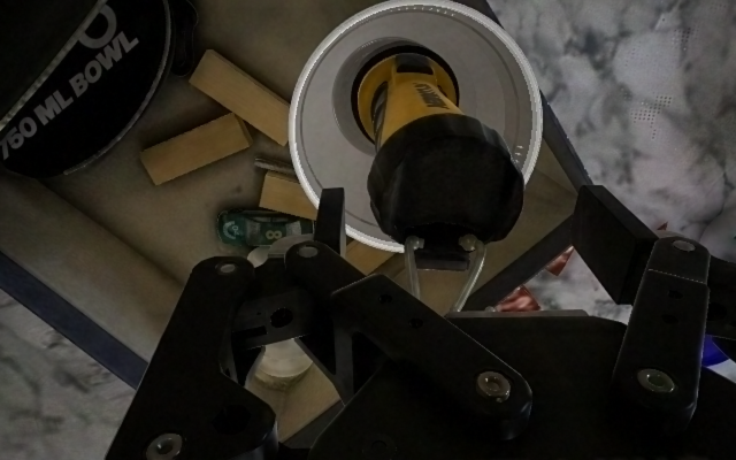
What distance along the pointing axis separates the jaws from the wooden block at (x=219, y=73)? Answer: around 18.1 centimetres
What distance along the pointing axis separates the jaws from the surface at (x=109, y=185)? Answer: around 18.3 centimetres
What distance along the pointing axis separates the jaws from the surface at (x=32, y=291)? Answer: around 7.6 centimetres
What distance along the pointing axis separates the jaws from the surface at (x=68, y=107)? Answer: around 16.6 centimetres
Shift the hand to face the wooden block at (x=219, y=73): how much over and up or down? Answer: left 12.6 centimetres / up 0.8 centimetres
Aligning with the surface at (x=32, y=291). Lateral correction? Vertical correction? Answer: left 22.1 centimetres / down 9.2 centimetres
